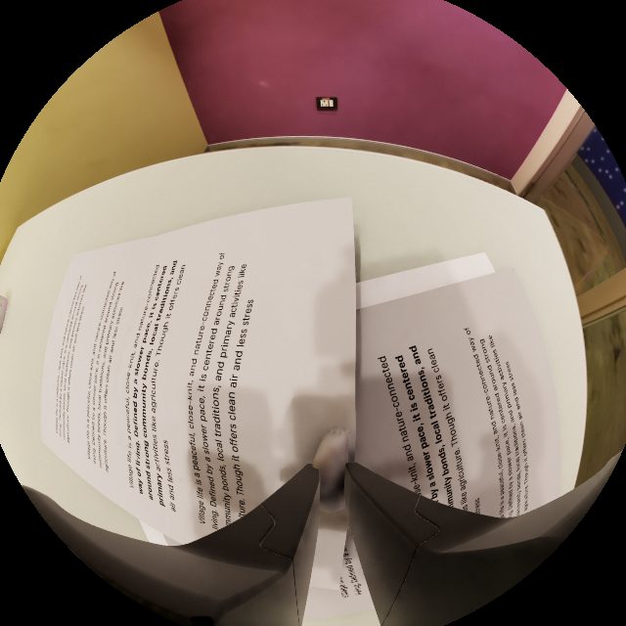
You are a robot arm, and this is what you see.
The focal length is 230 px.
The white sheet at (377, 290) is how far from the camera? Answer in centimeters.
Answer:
Looks like 13.2cm.
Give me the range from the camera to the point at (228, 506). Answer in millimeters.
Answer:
Approximately 81mm.
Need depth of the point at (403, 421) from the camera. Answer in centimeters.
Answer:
Around 10.6cm.
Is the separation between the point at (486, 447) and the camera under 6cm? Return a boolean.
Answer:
false
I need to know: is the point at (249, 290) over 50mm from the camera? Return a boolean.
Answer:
true
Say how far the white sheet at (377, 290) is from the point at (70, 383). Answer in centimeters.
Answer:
Around 25.4cm, point to point.
